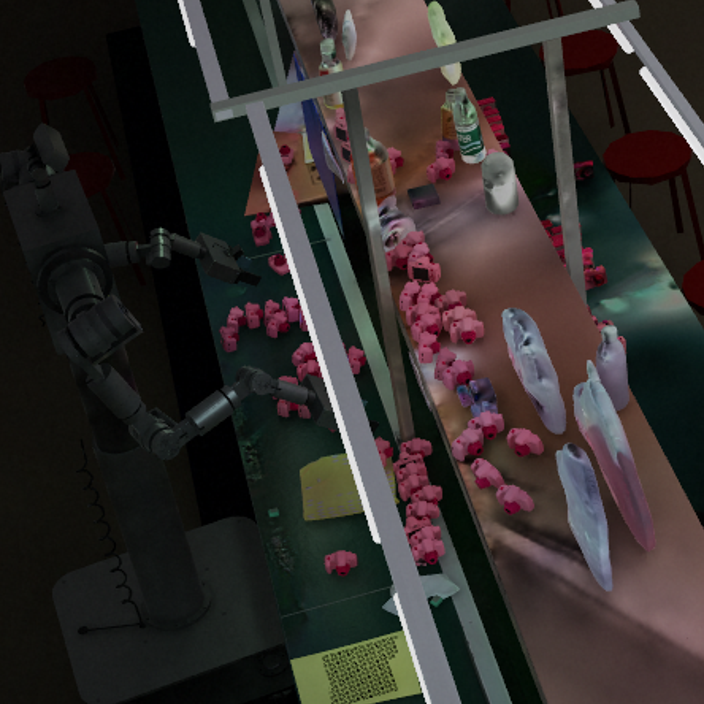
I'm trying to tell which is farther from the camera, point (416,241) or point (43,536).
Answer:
point (43,536)
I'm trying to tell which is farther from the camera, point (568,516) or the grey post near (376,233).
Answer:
the grey post near (376,233)
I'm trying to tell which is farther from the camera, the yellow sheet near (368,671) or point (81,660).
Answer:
point (81,660)
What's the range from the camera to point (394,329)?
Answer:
approximately 14.8 feet
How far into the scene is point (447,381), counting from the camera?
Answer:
approximately 13.6 feet
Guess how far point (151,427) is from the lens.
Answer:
approximately 13.3 feet
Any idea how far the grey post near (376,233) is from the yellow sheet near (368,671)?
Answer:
approximately 3.4 feet
